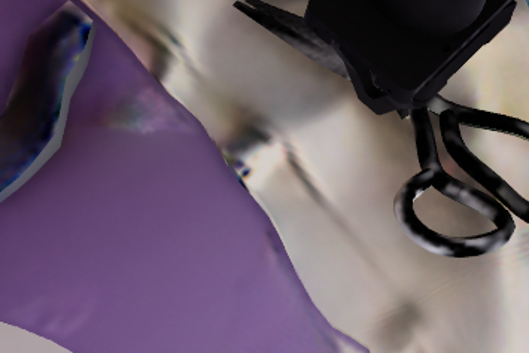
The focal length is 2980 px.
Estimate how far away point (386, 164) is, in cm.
145.6
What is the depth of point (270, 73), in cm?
149.7
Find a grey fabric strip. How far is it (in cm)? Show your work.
Position in the image: (35, 140)
Opposite edges: (10, 93), (68, 112)
Size in the image = √((68 − 10)² + (112 − 93)²) = 61 px
Physical size ≈ 3.1 cm
Distance from the camera = focal length × physical size / size in the image = 2980 × 3.1 / 61 = 151.4 cm
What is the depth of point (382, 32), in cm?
136.2
